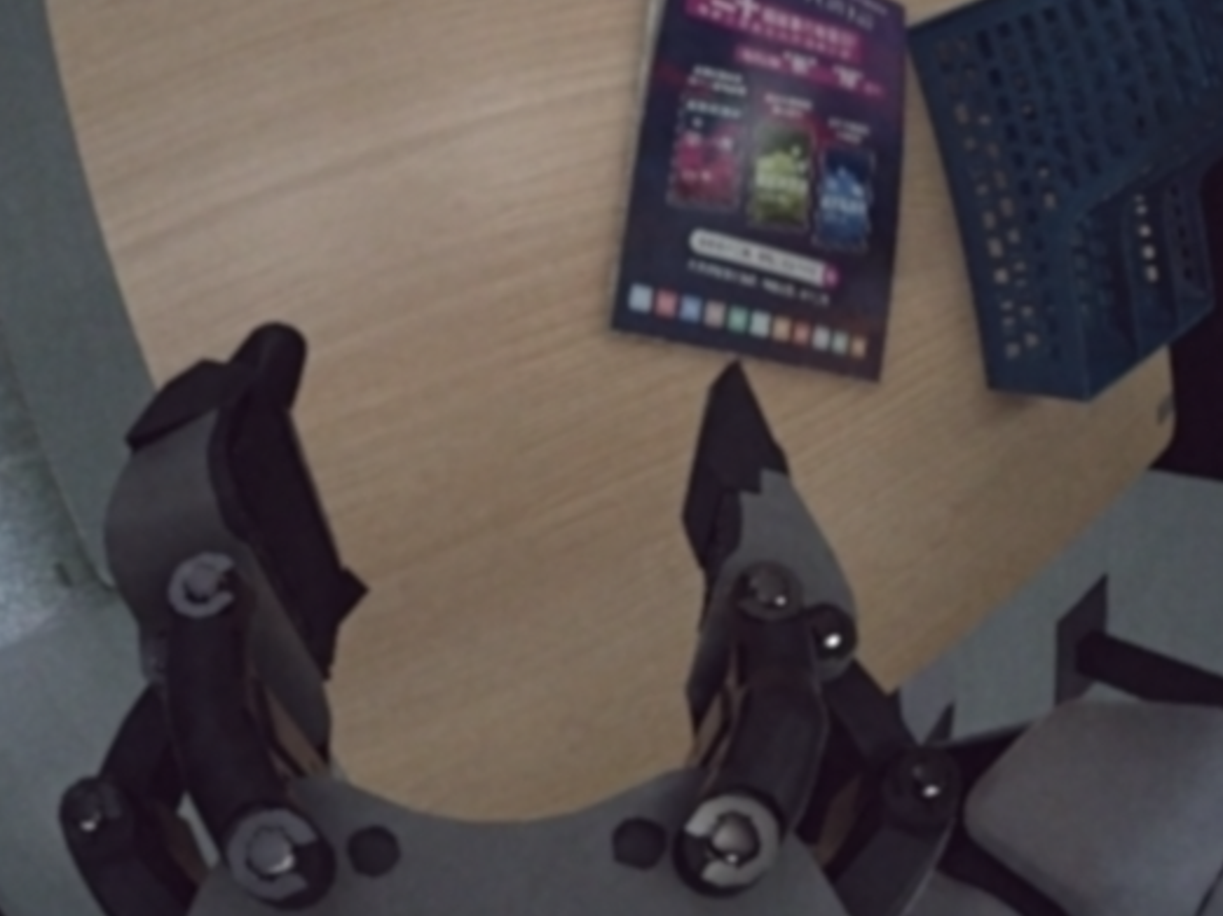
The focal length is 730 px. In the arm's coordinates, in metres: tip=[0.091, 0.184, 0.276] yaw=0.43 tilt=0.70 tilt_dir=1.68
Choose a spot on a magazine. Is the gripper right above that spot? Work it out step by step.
Magazine: at (757, 50)
Spot straight below the gripper: (399, 360)
Gap right in the image ~ 0.207 m
Gap up in the image ~ 0.165 m
Image right, in the arm's axes = (cos(yaw), sin(yaw)) = (cos(0.43), sin(0.43)) = (0.909, 0.417)
Image up, in the arm's axes = (-sin(yaw), cos(yaw)) = (-0.417, 0.909)
Move = gap right * image right + gap up * image up = 0.207 * (0.909, 0.417) + 0.165 * (-0.417, 0.909) = (0.119, 0.236) m
Goal = tip + move = (0.091, 0.184) + (0.119, 0.236) = (0.210, 0.420) m
Length of the move = sqrt(0.119**2 + 0.236**2) = 0.264 m
Lined up (within 0.02 m)? 0.264 >= 0.02, so no
